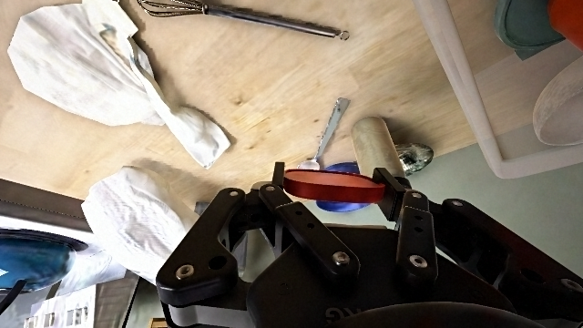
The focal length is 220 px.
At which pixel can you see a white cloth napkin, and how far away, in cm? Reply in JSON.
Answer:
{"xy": [51, 45], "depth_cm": 19.9}

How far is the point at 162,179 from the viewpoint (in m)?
0.35

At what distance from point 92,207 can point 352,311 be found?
437 mm

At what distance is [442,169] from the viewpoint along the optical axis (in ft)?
1.18

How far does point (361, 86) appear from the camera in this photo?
0.25m

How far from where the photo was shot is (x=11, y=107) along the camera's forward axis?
25.7cm

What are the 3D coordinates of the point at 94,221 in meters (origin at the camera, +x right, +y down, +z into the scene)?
(-0.318, 0.093, 0.360)

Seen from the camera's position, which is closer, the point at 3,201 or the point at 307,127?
the point at 307,127

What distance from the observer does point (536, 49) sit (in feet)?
0.70

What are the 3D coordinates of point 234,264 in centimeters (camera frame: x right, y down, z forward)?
(-1.9, 3.3, 7.3)

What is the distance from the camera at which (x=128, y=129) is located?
293 millimetres

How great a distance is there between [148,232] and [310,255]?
373 mm

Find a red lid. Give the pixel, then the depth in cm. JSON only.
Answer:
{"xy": [342, 188], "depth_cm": 12.9}

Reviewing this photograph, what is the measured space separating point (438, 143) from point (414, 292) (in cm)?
34.1

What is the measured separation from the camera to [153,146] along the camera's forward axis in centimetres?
32.1

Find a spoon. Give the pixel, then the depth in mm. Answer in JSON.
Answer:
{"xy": [344, 104], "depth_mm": 269}

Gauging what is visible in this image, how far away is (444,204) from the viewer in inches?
4.57

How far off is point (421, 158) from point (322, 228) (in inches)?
12.37

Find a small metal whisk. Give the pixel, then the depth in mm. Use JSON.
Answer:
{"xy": [281, 23], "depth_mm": 187}

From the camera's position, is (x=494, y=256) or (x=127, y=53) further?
(x=127, y=53)

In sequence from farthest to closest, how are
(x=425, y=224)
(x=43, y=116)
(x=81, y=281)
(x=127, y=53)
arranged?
(x=81, y=281) → (x=43, y=116) → (x=127, y=53) → (x=425, y=224)
